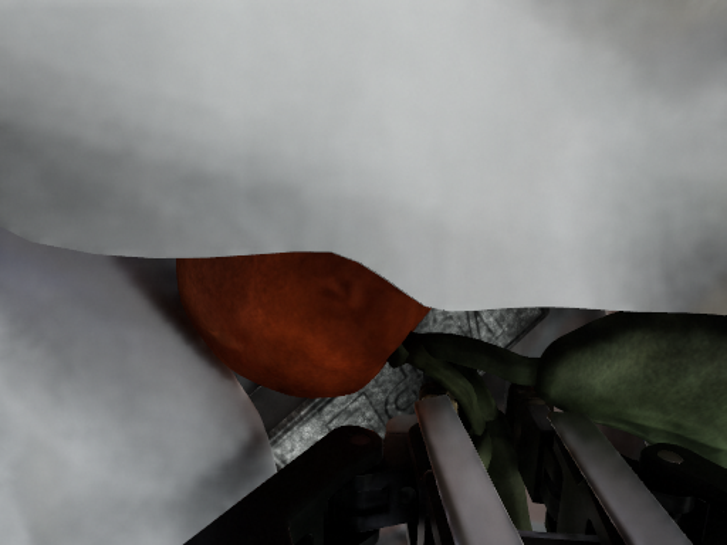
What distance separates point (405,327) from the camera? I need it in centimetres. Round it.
The camera is 12 centimetres from point (405,327).
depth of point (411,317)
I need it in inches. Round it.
Close to 5 inches.
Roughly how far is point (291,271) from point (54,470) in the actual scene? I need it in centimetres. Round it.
6 centimetres
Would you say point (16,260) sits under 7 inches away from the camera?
Yes.
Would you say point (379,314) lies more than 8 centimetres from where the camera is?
Yes.
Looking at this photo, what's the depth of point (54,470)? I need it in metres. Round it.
Roughly 0.08 metres from the viewpoint.
